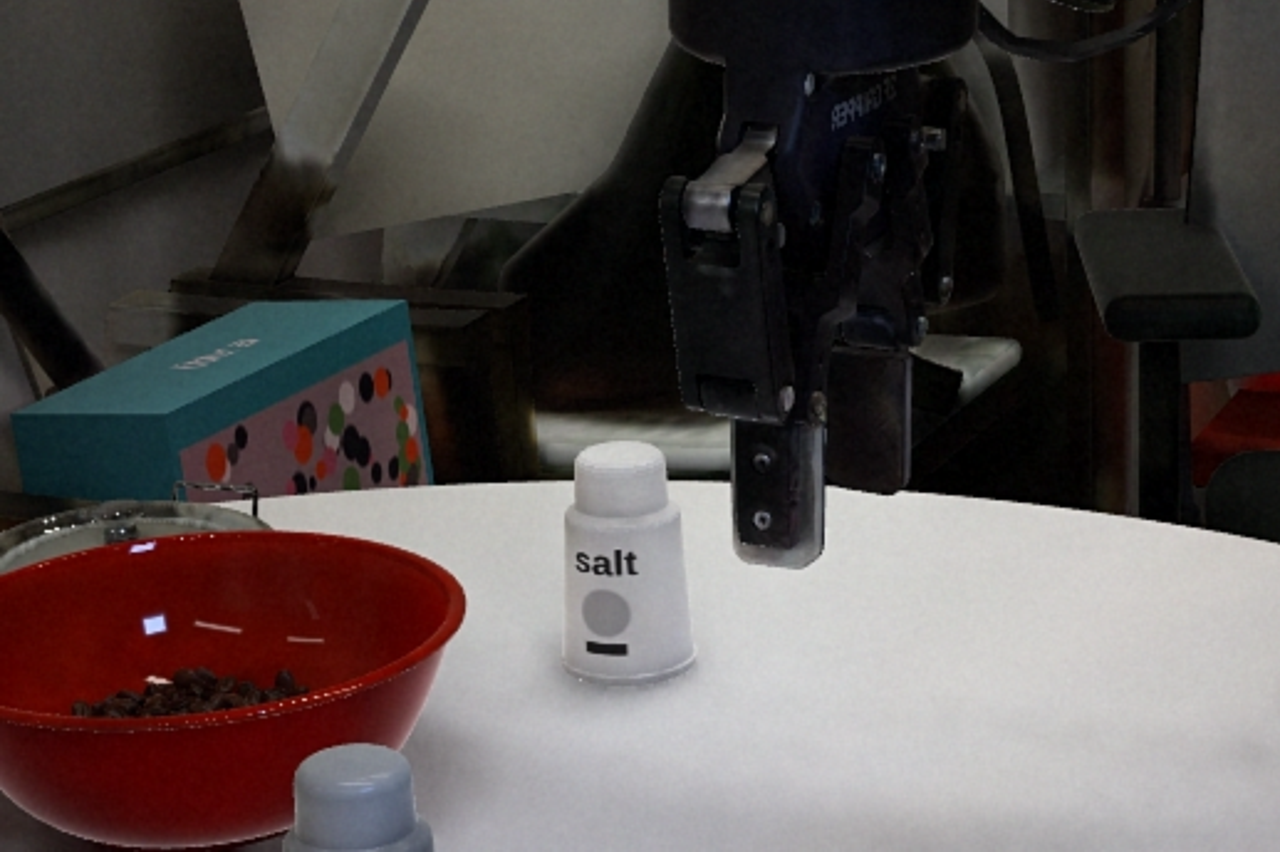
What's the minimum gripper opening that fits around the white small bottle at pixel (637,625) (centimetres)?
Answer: approx. 4.0 cm
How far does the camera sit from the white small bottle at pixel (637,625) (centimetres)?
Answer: approx. 106.5 cm
